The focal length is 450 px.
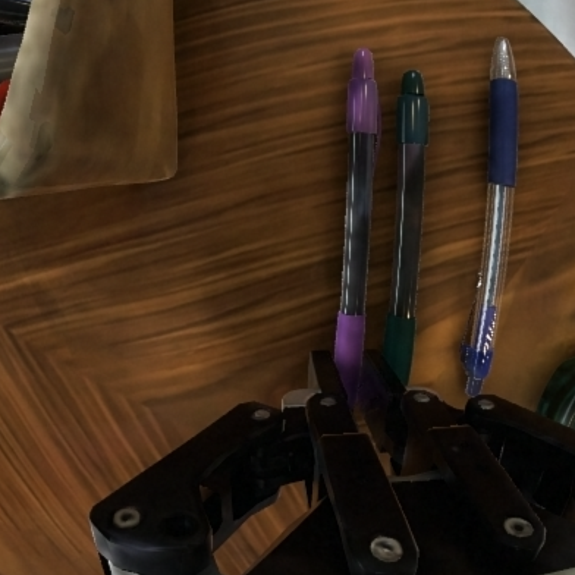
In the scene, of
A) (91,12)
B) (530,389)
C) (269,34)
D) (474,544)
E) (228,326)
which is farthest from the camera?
(530,389)

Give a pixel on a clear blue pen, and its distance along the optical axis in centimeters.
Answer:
[496,254], 15.3 centimeters

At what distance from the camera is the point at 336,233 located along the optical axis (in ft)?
0.51

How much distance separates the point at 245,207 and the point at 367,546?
0.375 ft

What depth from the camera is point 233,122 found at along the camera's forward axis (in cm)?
14.4

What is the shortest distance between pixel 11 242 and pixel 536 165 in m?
0.20

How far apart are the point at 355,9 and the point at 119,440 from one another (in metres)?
0.19

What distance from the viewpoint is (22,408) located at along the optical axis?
0.526 feet

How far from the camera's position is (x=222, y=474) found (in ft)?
0.30

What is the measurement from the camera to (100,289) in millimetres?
152

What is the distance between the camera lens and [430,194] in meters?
0.16

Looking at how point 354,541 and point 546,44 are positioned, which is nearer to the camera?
point 354,541

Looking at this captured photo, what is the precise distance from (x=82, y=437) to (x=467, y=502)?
0.497 ft

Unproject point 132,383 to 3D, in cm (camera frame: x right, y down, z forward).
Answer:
(-5.9, 3.6, 16.2)

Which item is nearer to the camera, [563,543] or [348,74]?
[563,543]

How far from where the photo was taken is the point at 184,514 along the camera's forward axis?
7.4 cm

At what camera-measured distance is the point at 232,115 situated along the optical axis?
143mm

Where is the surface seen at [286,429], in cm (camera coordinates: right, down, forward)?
(0.0, 3.7, 11.5)
